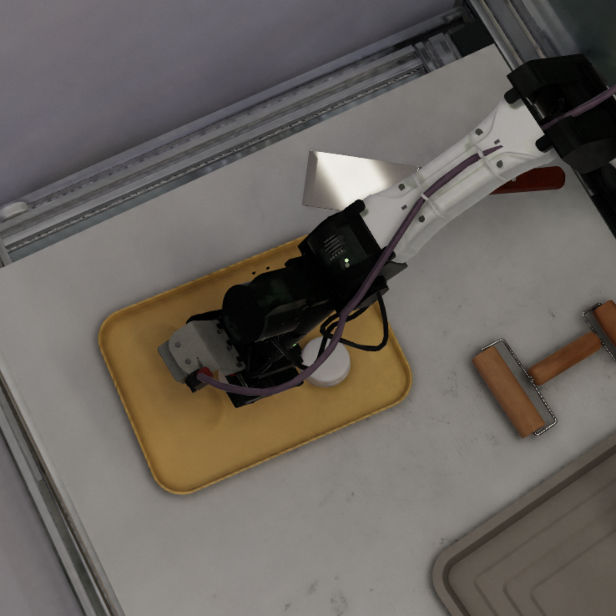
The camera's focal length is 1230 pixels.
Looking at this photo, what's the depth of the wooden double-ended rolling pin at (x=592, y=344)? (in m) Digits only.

1.40

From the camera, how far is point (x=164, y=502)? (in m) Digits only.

1.34

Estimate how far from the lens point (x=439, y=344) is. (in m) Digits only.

1.42

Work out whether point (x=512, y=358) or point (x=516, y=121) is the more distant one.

point (x=512, y=358)

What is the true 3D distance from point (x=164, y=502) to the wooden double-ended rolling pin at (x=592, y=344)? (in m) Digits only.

0.51

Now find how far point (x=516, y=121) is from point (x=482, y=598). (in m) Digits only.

0.54

